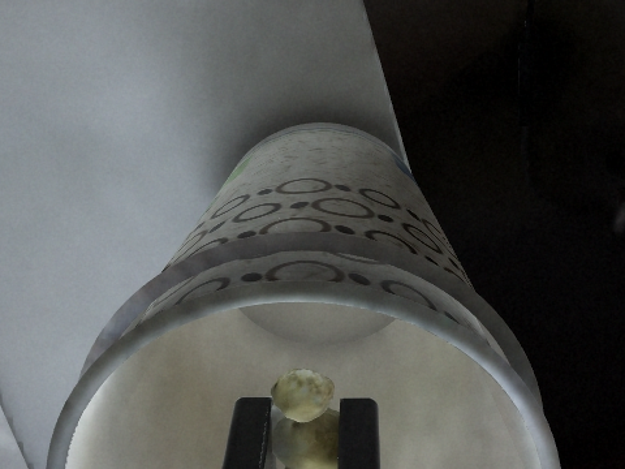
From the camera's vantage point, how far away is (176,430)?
226mm

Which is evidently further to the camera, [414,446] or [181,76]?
[181,76]

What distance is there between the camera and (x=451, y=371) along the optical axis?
0.235 meters

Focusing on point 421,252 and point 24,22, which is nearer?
point 421,252

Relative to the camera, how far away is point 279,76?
275 millimetres

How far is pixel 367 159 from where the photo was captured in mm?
245

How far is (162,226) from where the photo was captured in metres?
0.294

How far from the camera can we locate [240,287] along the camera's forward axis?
15.6 cm

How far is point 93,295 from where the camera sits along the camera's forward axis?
0.998 feet

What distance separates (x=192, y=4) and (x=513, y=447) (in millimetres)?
147

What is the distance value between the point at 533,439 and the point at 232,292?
57 millimetres

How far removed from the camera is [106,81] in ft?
0.909

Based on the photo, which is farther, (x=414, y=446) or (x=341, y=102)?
(x=341, y=102)

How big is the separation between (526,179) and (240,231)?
2.982 ft

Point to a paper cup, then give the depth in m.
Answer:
(350, 188), 0.213 m

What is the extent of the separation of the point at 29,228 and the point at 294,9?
10.2 cm

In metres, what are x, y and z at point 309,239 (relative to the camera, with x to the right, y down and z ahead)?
(-0.001, 0.001, 0.170)

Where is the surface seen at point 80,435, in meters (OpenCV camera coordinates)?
(-0.041, 0.035, 0.176)
